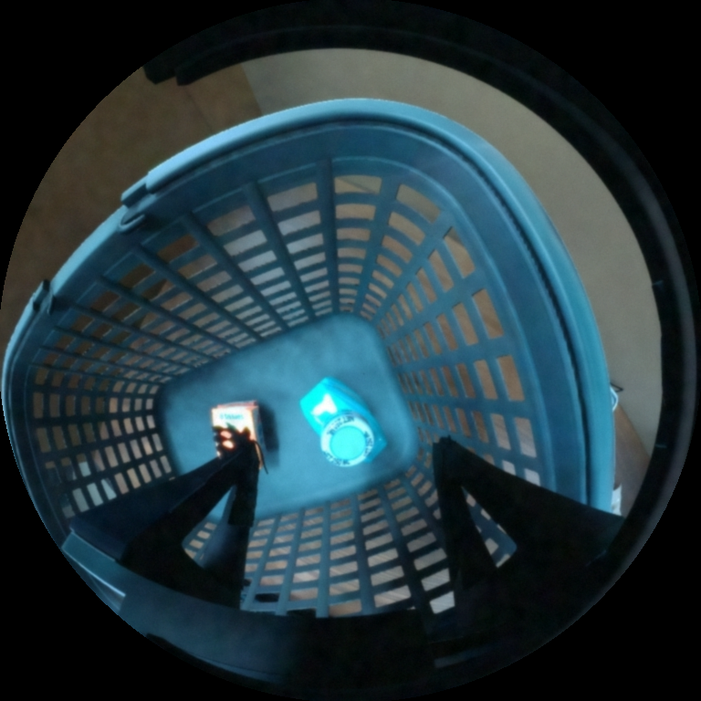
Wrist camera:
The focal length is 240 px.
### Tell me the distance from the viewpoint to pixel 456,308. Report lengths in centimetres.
35.0 cm

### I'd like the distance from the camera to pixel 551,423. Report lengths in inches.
3.2 in

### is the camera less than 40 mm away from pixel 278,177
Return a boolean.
false

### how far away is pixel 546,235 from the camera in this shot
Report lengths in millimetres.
64 mm

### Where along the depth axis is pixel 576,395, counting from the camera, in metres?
0.066 m

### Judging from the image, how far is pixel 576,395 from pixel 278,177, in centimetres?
16.3 cm

